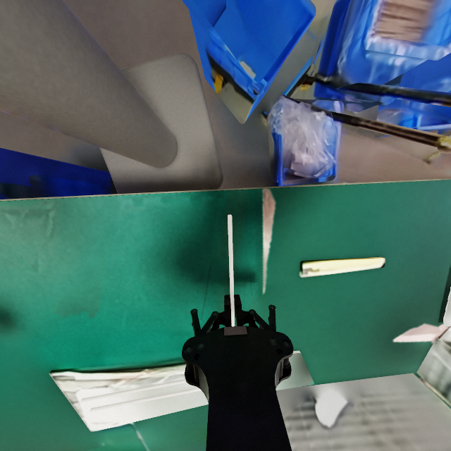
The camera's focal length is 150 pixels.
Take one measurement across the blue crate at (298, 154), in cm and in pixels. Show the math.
True size: about 33.6 cm
Edge pixels: (268, 139), (339, 145)
Apparent size = sqrt((339 - 268)^2 + (145 - 139)^2) = 71 px
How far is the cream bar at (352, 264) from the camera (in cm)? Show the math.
True size: about 12.9 cm
Edge pixels: (299, 269), (385, 261)
Apparent size = sqrt((385 - 299)^2 + (269 - 261)^2) = 86 px
Depth = focal length * true size / apparent size = 150 * 12.9 / 86 = 22.5 cm
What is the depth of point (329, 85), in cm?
66.0
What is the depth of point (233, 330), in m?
0.133
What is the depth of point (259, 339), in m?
0.125
